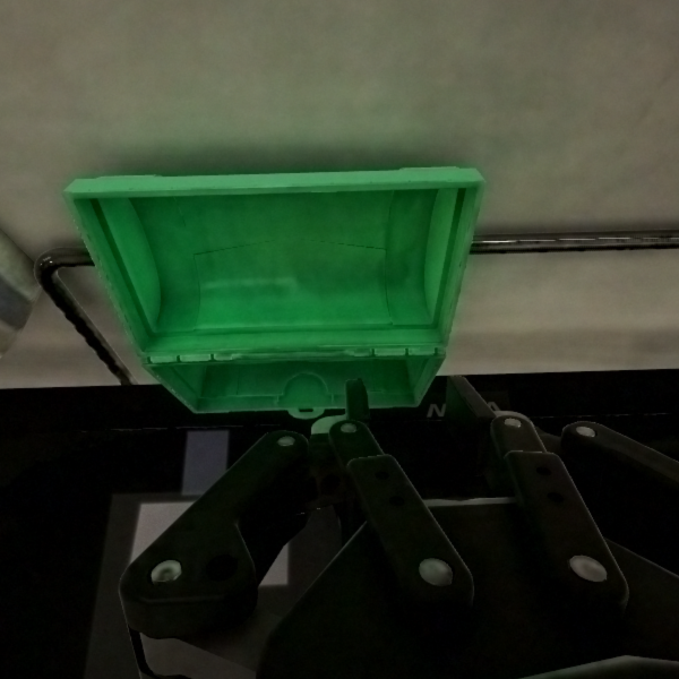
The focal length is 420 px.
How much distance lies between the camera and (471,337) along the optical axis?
312mm

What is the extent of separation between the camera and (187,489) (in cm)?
25.0

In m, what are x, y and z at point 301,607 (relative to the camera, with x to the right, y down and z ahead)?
(-0.007, 0.046, 0.072)

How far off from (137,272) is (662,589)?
0.614 feet

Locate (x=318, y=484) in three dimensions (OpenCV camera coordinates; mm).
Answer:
(-6, 41, 118)

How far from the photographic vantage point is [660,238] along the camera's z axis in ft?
0.660

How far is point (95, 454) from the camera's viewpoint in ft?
0.848

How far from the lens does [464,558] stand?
8.0cm

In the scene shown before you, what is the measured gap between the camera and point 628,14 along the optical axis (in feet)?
0.397

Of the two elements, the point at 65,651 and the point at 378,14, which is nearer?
the point at 378,14

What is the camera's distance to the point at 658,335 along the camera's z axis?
32.1cm

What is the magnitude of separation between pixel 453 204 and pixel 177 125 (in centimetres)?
10.2

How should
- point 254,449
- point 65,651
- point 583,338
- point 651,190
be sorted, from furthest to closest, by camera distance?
1. point 583,338
2. point 65,651
3. point 651,190
4. point 254,449

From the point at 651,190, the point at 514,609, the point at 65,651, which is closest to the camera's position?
the point at 514,609

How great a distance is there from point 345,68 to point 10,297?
0.197 meters

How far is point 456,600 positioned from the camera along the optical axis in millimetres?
65

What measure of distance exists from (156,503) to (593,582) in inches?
9.48

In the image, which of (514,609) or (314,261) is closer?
(514,609)

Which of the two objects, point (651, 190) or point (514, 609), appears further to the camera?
point (651, 190)

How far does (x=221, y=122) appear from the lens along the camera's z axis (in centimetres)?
14.6

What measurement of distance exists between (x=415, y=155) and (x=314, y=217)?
4.7 centimetres

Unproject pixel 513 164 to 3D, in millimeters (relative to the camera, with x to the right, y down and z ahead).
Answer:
(69, -70, 168)

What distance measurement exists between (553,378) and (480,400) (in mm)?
163
